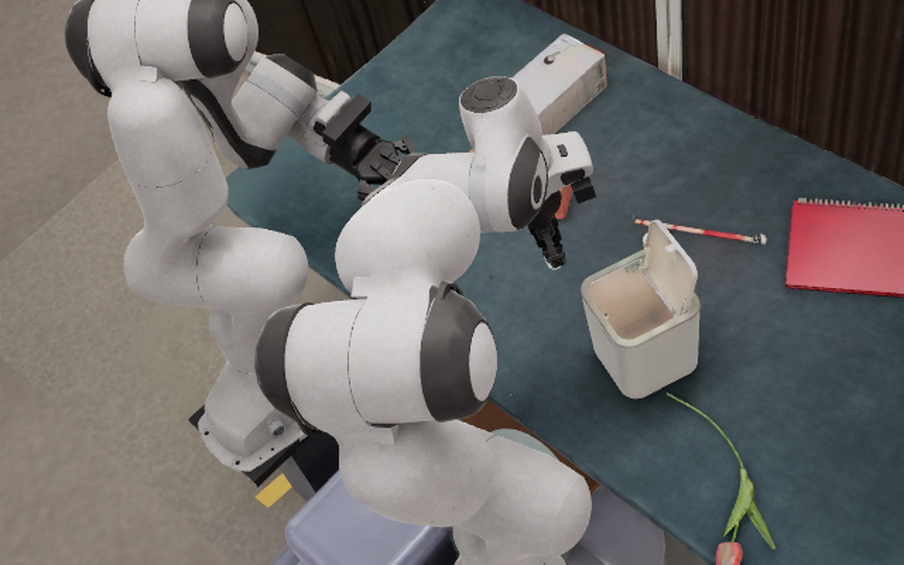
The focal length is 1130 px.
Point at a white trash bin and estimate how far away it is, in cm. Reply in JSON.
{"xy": [646, 319], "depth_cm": 175.7}
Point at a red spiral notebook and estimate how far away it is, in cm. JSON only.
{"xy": [865, 242], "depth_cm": 175.9}
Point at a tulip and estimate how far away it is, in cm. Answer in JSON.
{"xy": [747, 492], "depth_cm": 155.9}
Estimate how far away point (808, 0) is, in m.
1.88
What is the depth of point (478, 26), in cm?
222.1
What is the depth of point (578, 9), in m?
2.31
